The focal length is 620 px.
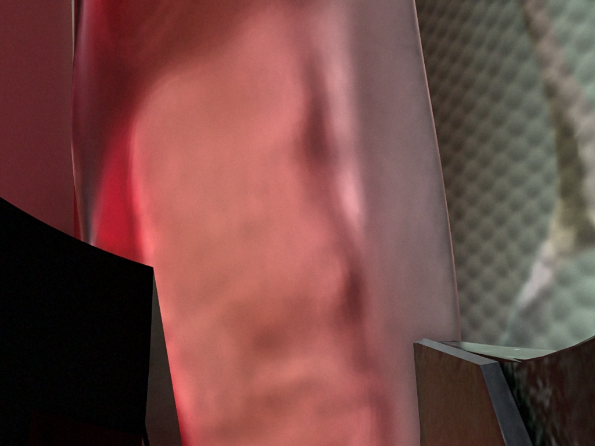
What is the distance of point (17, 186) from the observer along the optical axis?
28.4cm

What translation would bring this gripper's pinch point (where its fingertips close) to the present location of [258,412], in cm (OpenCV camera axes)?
(0.2, 1.4, -0.6)

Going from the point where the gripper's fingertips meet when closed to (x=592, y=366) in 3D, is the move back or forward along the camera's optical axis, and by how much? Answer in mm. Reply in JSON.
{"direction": "back", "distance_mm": 76}

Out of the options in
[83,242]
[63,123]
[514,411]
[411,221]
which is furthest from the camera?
[63,123]

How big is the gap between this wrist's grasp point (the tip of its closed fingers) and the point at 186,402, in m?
0.020

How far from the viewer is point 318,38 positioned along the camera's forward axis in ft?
0.381

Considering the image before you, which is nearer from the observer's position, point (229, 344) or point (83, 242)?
point (83, 242)

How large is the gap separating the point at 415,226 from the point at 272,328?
33mm

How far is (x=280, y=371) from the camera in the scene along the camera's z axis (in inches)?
4.63

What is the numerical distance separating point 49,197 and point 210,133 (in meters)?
0.263

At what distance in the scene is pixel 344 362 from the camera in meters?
0.115

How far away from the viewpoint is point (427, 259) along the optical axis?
0.109 m

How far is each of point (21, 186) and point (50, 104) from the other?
0.234ft

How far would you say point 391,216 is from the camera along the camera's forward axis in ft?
0.364

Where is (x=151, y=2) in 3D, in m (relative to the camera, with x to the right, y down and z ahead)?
(-0.030, -0.046, 0.127)

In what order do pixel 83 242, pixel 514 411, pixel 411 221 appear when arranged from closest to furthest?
1. pixel 83 242
2. pixel 514 411
3. pixel 411 221

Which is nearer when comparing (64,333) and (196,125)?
(64,333)

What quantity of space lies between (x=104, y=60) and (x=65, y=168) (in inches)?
10.80

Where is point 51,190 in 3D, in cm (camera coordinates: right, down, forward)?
(-14.3, -1.9, 35.8)

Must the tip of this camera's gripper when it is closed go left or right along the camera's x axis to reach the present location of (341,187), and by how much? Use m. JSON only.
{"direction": "right", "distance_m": 0.018}

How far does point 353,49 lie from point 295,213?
3.2cm

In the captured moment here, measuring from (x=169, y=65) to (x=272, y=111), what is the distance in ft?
0.089

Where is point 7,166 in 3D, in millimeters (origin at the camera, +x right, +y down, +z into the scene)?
(-122, -24, 258)

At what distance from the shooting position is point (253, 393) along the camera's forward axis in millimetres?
120

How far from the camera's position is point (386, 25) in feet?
0.370

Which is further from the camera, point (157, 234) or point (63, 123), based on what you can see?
point (63, 123)

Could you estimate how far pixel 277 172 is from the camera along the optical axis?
4.58 inches
